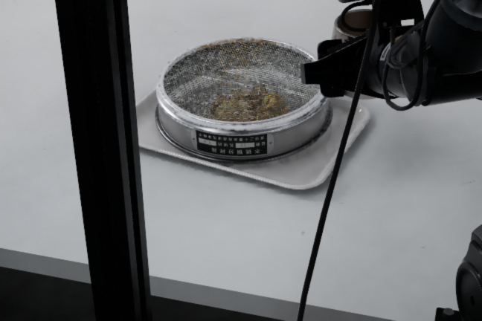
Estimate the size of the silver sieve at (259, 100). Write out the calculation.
True span ~ 19.3 cm
Opposite edges: (157, 100), (331, 100)
Span in the image = 331 - 157 = 174 px
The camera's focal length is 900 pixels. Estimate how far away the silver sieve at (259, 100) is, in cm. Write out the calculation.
Distance = focal length * true span / span in the image = 900 * 19.3 / 174 = 99.8 cm
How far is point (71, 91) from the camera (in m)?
0.516
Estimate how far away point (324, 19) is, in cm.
128.0
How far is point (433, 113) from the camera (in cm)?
105.8
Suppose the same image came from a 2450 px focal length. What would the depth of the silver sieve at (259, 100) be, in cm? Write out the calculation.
Distance = focal length * true span / span in the image = 2450 * 19.3 / 174 = 271.8 cm
